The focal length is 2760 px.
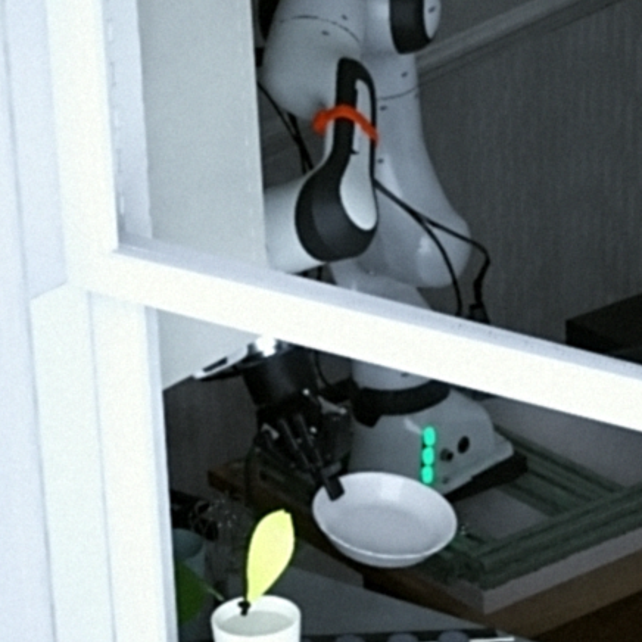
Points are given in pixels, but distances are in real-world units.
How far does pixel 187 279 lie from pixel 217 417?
8.407 feet

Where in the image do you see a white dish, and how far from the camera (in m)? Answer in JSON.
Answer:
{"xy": [413, 526], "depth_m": 2.980}

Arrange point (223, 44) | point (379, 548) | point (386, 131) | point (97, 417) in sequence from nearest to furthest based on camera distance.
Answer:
point (97, 417), point (223, 44), point (379, 548), point (386, 131)

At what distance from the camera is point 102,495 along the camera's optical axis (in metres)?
2.28

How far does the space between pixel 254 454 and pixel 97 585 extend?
1.61 metres

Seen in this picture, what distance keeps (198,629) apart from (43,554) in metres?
0.82

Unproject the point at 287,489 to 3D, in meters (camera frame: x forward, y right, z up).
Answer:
(3.695, -0.044, -0.225)

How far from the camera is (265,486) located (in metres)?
3.79

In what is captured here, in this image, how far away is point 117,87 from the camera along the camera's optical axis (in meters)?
2.23

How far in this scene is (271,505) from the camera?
374.6 cm

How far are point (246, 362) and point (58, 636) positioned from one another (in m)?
0.72

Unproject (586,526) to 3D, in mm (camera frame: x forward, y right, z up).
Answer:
(3487, 336, -260)

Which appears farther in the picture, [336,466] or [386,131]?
[386,131]

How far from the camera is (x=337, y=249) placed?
115.25 inches

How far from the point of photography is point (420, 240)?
3.37 meters

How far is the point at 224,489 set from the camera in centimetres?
383.8

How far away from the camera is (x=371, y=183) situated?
9.772ft

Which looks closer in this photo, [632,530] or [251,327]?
[251,327]
